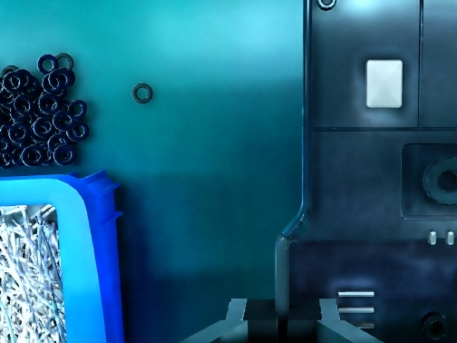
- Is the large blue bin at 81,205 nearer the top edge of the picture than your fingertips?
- Yes.
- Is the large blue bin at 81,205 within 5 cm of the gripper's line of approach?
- No.
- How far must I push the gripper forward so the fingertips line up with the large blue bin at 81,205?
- Roughly 6 cm.
